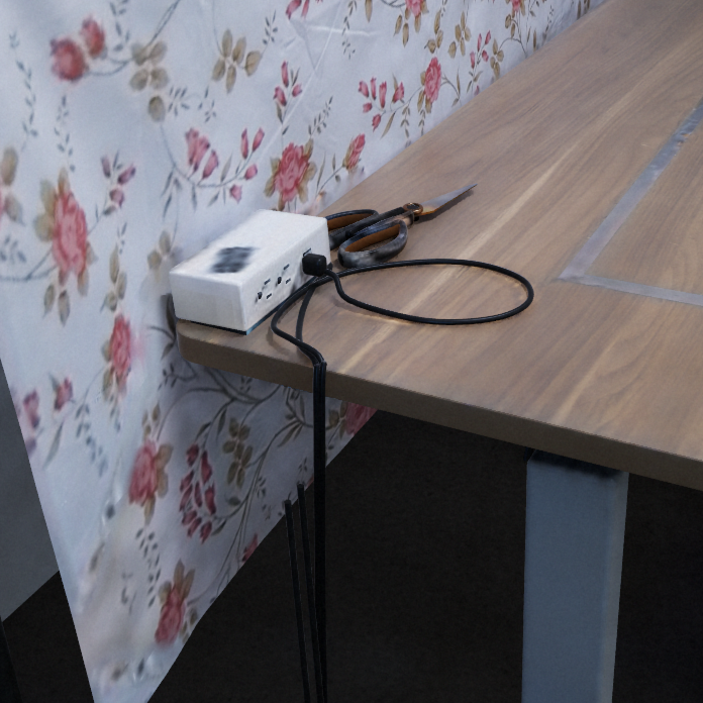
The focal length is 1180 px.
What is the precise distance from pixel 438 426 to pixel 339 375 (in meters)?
1.509

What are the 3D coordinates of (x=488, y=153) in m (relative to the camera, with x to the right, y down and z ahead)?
(0.148, -0.215, 1.278)

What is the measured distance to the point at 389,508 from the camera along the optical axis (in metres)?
2.160

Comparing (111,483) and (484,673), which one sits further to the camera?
(484,673)

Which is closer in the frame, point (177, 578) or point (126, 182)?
point (126, 182)

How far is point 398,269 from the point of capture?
1.041 meters

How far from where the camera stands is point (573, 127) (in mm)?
1333

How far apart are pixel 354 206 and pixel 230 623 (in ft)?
3.188

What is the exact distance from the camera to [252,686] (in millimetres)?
1797

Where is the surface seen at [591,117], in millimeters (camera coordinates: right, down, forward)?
(277, -270, 1360)

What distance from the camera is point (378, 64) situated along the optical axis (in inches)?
47.88

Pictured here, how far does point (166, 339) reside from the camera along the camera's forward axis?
3.257ft

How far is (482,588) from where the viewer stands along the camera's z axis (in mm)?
1959

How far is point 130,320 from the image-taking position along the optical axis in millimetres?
930

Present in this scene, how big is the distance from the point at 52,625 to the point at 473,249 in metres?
1.188

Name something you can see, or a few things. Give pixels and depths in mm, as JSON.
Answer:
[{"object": "white power box", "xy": [257, 268], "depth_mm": 947}, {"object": "scissors", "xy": [358, 229], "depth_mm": 1085}]

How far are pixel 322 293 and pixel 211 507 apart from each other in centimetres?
23.7

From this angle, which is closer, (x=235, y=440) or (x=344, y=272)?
(x=344, y=272)
